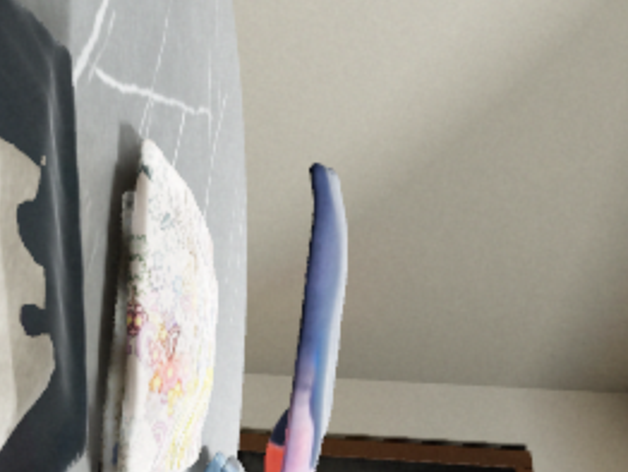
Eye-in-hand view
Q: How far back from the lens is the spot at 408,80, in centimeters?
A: Around 181.7 cm.
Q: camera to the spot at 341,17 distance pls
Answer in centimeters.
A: Approximately 162.9 cm.
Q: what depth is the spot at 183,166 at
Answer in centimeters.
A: Estimated at 68.9 cm.
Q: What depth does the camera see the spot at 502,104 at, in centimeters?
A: 189.4 cm.
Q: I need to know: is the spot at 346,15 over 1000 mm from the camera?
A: Yes.
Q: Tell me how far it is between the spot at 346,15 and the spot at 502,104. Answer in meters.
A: 0.573 m
